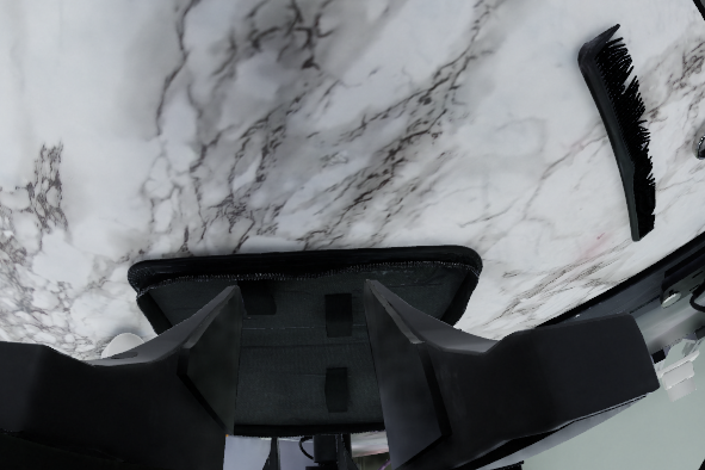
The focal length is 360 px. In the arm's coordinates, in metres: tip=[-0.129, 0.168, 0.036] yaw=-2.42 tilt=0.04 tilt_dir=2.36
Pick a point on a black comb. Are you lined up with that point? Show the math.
Black comb: at (620, 130)
Spot straight below the gripper: (301, 213)
Gap right in the picture ~ 0.147 m
Gap up in the picture ~ 0.060 m
Picture right, in the arm's axes = (cos(yaw), sin(yaw)) = (cos(-2.42), sin(-2.42)) = (-0.751, -0.661)
Picture up, in the arm's axes = (-sin(yaw), cos(yaw)) = (0.661, -0.751)
Move = gap right * picture right + gap up * picture up = 0.147 * (-0.751, -0.661) + 0.060 * (0.661, -0.751) = (-0.071, -0.142) m
Goal = tip + move = (-0.129, 0.168) + (-0.071, -0.142) = (-0.200, 0.026) m
Length of the move = sqrt((-0.071)**2 + (-0.142)**2) = 0.159 m
Lined up (within 0.02 m)? 0.159 >= 0.02, so no
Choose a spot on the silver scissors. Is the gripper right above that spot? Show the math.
Silver scissors: at (703, 154)
Spot straight below the gripper: (301, 213)
Gap right in the picture ~ 0.232 m
Gap up in the picture ~ 0.059 m
Picture right, in the arm's axes = (cos(yaw), sin(yaw)) = (cos(-2.42), sin(-2.42)) = (-0.751, -0.661)
Picture up, in the arm's axes = (-sin(yaw), cos(yaw)) = (0.661, -0.751)
Move = gap right * picture right + gap up * picture up = 0.232 * (-0.751, -0.661) + 0.059 * (0.661, -0.751) = (-0.135, -0.198) m
Goal = tip + move = (-0.129, 0.168) + (-0.135, -0.198) = (-0.264, -0.030) m
Length of the move = sqrt((-0.135)**2 + (-0.198)**2) = 0.240 m
Lined up (within 0.02 m)? 0.240 >= 0.02, so no
